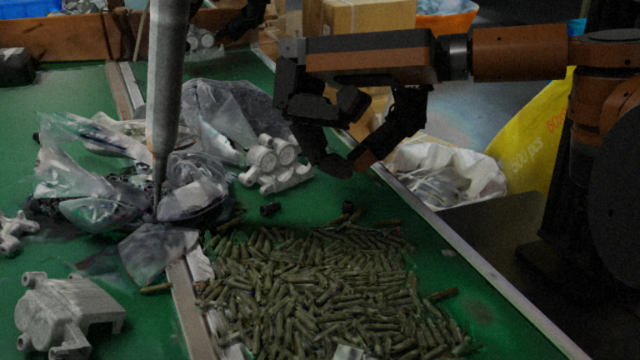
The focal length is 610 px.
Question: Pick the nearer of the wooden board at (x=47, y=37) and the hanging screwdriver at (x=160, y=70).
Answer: the hanging screwdriver

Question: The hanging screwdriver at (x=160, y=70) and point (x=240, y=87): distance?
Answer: 13.4 inches

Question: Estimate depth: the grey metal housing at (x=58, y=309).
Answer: 19.5 inches

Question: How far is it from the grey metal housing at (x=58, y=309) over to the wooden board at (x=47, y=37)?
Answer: 29.9 inches

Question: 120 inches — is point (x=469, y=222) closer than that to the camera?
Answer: yes

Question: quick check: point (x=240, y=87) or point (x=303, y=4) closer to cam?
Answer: point (x=240, y=87)

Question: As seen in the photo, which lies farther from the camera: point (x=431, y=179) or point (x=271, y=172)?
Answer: point (x=431, y=179)

